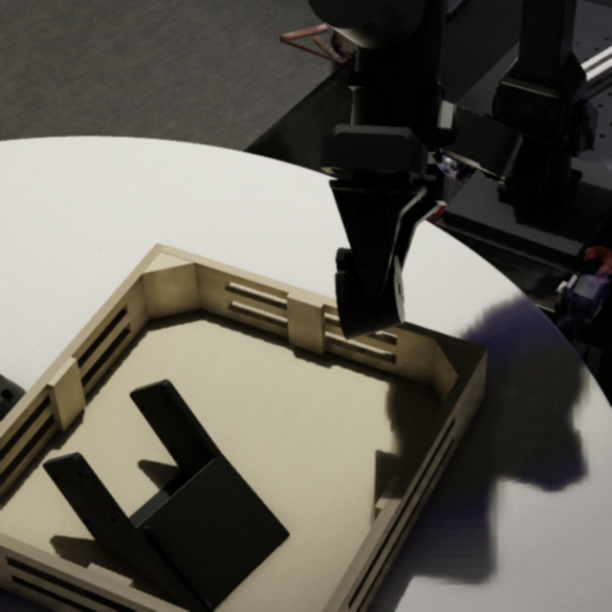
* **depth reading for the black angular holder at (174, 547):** 93.0 cm
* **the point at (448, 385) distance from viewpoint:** 103.3 cm
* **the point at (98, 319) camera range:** 106.3 cm
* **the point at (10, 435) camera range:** 99.2 cm
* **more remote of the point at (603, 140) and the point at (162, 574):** The point at (603, 140)
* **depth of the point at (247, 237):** 120.7 cm
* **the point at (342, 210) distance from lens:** 90.0 cm
